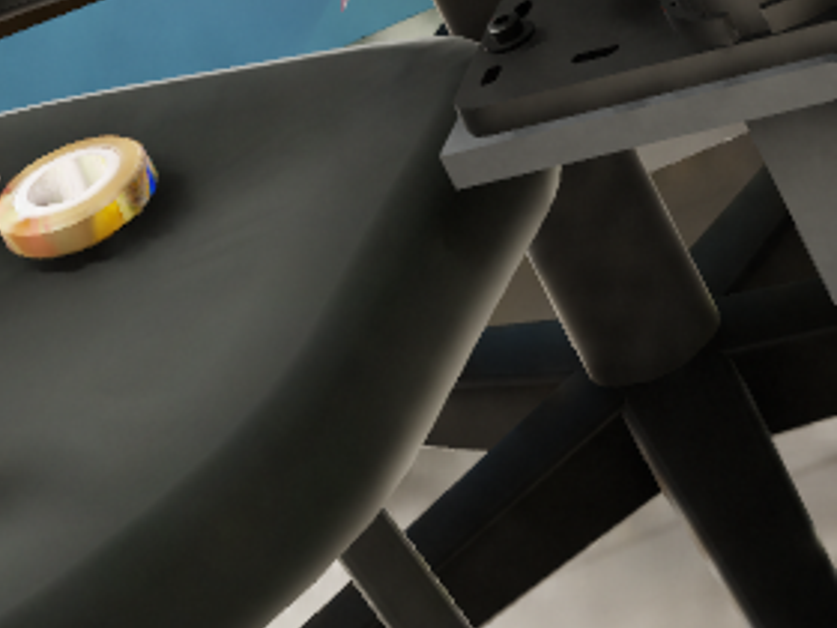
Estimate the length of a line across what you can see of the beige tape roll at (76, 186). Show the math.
Real size ≈ 5.0 cm
Edge pixels: (0, 234), (148, 160)
Size in pixels = √((148 - 0)² + (234 - 160)²) = 165 px
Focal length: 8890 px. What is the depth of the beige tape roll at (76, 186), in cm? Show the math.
Distance = focal length × real size / size in pixels = 8890 × 5.0 / 165 = 269.4 cm
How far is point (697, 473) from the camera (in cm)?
300.5
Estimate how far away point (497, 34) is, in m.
2.592
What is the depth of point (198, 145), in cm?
271.8
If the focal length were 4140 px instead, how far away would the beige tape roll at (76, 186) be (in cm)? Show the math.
Distance = focal length × real size / size in pixels = 4140 × 5.0 / 165 = 125.5 cm
